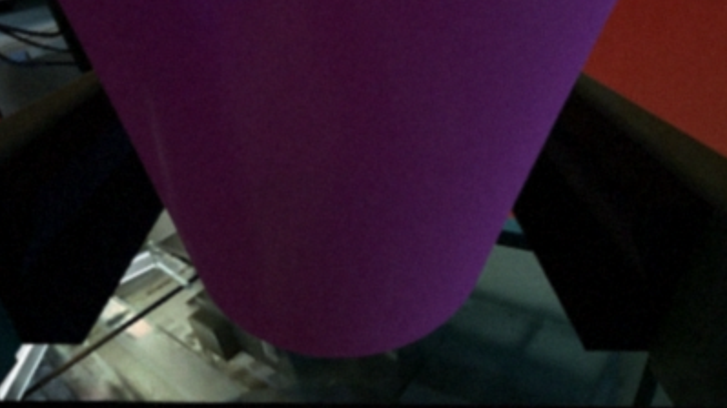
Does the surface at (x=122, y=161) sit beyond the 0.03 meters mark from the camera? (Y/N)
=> Y
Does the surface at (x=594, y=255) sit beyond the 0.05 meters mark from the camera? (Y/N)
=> Y
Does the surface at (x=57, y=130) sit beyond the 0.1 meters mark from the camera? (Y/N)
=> N
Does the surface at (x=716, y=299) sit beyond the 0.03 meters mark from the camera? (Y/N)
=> Y
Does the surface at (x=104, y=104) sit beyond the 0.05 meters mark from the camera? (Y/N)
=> Y
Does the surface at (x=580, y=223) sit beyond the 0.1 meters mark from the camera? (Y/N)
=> N
